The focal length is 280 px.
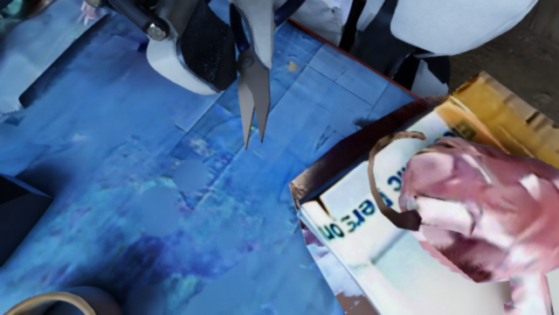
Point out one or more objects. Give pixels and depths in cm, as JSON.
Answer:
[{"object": "blue handled scissors", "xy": [258, 97], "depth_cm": 14.9}]

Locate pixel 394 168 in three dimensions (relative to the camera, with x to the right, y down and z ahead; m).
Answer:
(0.083, 0.008, 0.199)

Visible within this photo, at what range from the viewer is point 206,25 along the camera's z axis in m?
0.15

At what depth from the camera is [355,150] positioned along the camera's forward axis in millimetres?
330

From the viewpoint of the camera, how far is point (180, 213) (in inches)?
11.38

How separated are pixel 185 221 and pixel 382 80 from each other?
0.985 feet

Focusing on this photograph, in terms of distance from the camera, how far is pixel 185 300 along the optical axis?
0.27m

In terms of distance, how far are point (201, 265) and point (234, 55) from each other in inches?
8.11

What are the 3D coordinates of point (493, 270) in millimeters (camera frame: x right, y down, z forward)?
(114, 60, 147)

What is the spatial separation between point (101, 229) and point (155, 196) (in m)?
0.06

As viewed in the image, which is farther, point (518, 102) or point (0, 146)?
point (0, 146)

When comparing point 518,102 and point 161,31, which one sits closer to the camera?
point 161,31

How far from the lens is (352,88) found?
0.36 metres

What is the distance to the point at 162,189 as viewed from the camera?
0.967ft

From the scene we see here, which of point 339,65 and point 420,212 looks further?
point 339,65

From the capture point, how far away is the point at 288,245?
291 millimetres

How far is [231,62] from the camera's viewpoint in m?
0.17

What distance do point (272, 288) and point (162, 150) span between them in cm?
18.8
